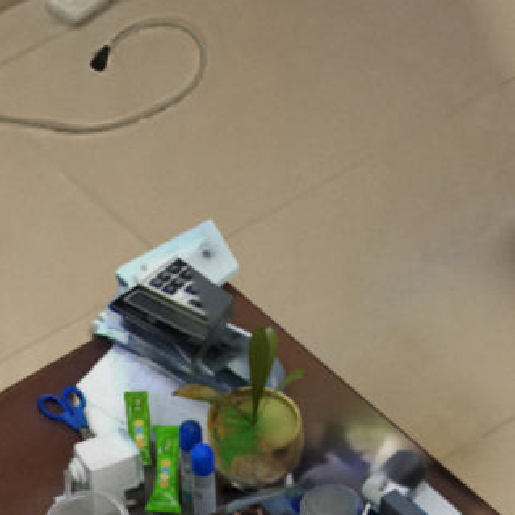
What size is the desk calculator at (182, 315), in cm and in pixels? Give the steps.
Actual span ≈ 12.3 cm
Opposite edges: (137, 283), (214, 339)
Apparent span = √((214 − 137)² + (339 − 283)²) = 95 px
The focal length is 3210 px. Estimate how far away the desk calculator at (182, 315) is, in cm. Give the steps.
Distance = focal length × actual span ÷ apparent span = 3210 × 12.3 ÷ 95 = 415.6 cm
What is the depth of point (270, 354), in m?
3.826
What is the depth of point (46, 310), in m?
5.198
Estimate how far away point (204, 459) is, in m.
3.717
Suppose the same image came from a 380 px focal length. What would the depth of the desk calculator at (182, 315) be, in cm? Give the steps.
Distance = focal length × actual span ÷ apparent span = 380 × 12.3 ÷ 95 = 49.2 cm
